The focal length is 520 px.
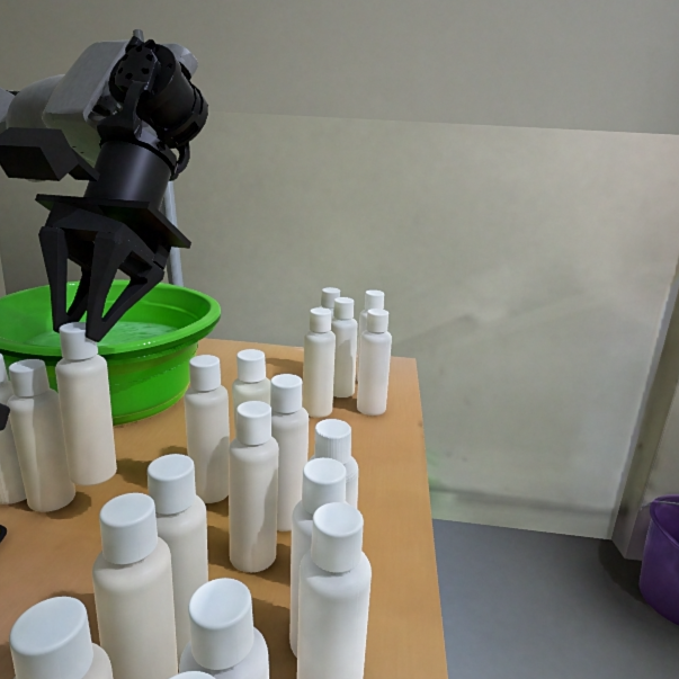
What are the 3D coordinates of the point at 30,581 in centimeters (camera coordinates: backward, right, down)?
(-37.8, -22.4, 17.6)

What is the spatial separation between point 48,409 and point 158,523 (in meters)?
0.196

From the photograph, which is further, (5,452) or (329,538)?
(5,452)

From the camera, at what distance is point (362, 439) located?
598 mm

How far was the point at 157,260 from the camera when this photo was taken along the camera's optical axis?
1.379 feet

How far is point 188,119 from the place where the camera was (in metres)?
0.446

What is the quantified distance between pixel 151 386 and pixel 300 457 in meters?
0.244

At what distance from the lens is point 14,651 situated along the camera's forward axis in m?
0.184

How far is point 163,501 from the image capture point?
28.6cm

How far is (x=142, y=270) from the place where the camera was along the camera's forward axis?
417mm

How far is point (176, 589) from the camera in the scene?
300 mm

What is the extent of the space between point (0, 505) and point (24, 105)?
421 mm

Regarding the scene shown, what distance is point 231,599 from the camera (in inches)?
8.44

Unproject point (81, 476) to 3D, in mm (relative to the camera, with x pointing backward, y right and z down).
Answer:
(-417, -207, 110)

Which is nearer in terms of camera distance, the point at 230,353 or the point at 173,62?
the point at 173,62

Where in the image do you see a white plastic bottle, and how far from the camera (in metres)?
(92,382), 0.397 metres

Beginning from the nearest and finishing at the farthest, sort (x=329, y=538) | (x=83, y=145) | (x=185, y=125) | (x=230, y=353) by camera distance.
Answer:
(x=329, y=538) → (x=185, y=125) → (x=83, y=145) → (x=230, y=353)

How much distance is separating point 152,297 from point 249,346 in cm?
18.4
